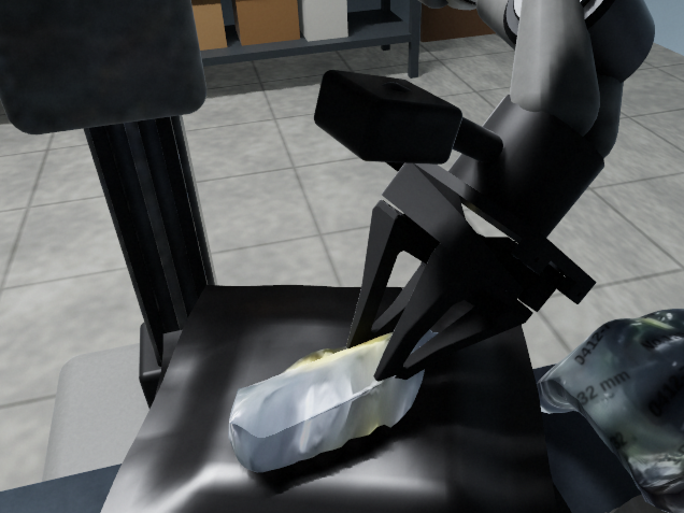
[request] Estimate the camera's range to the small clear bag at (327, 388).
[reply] Approximately 28.7 centimetres.
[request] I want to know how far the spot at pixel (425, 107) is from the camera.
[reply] Approximately 21.7 centimetres.
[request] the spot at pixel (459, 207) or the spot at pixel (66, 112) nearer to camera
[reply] The spot at pixel (459, 207).
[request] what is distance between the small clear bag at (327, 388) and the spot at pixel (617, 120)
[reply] Approximately 18.5 centimetres.
